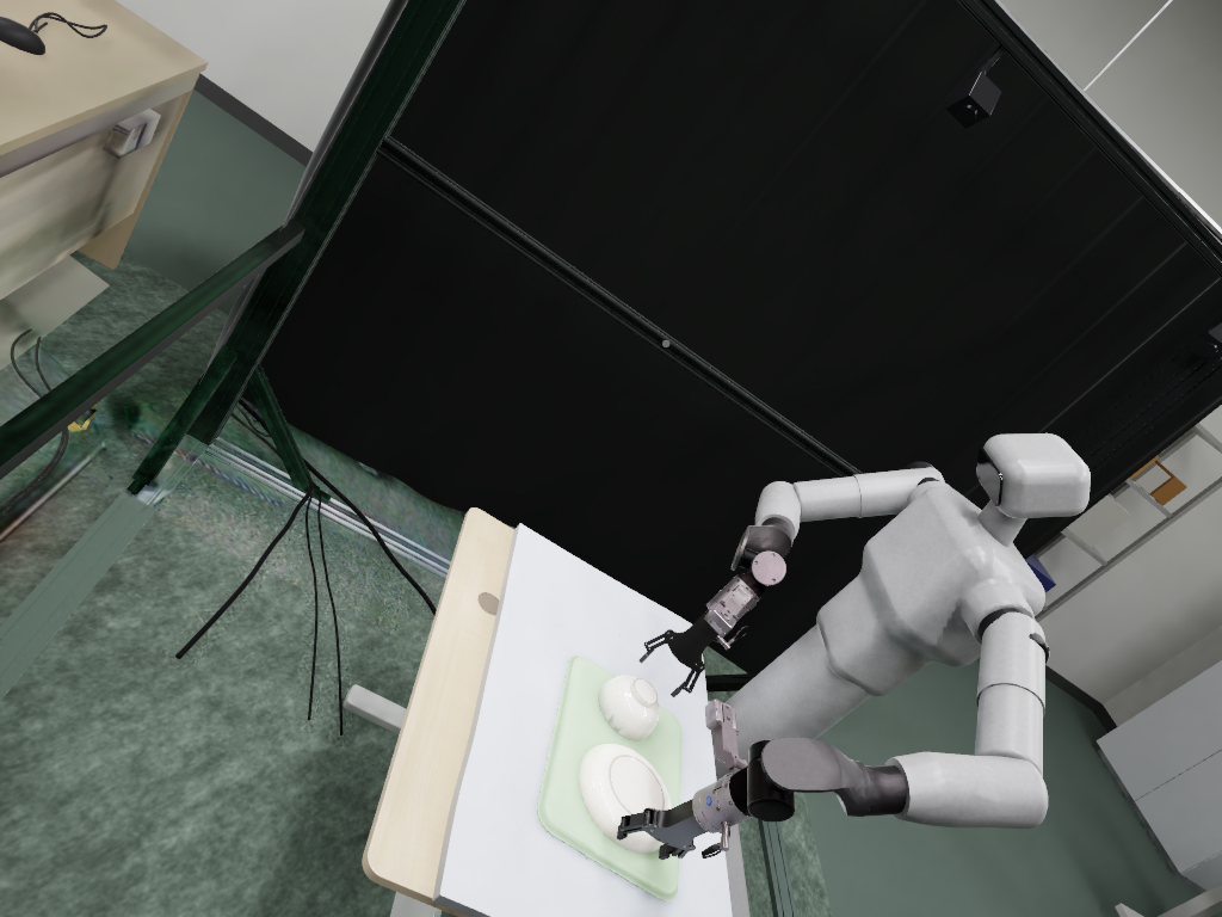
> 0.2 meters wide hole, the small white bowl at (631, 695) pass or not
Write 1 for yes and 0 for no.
1
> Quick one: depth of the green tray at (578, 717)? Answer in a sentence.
The green tray at (578, 717) sits 1.33 meters from the camera.
